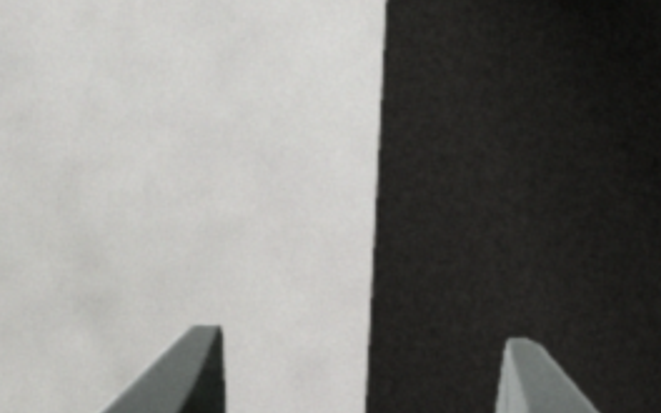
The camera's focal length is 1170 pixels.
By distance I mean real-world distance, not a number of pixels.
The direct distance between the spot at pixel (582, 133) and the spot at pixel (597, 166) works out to 1.5 centimeters.
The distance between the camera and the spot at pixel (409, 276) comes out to 49.2 centimeters.
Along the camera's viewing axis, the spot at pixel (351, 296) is 49.6 centimeters out.
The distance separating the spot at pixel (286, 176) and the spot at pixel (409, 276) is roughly 7.1 centimeters.
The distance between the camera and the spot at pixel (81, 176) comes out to 53.3 centimeters.
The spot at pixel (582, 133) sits 48.8 centimeters from the camera.
